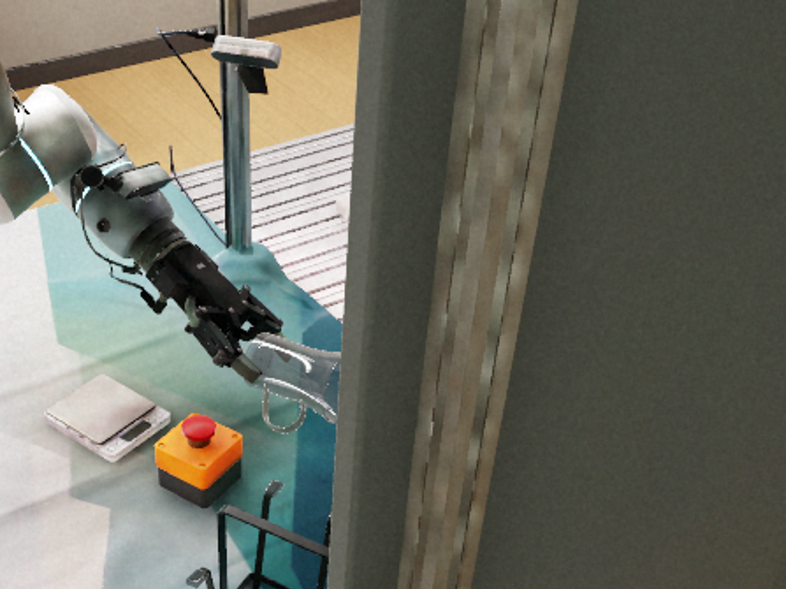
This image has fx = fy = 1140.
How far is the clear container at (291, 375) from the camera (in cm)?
143.1
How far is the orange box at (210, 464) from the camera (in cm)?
139.2
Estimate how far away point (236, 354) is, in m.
1.39
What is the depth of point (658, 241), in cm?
61.4
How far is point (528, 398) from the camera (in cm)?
62.8
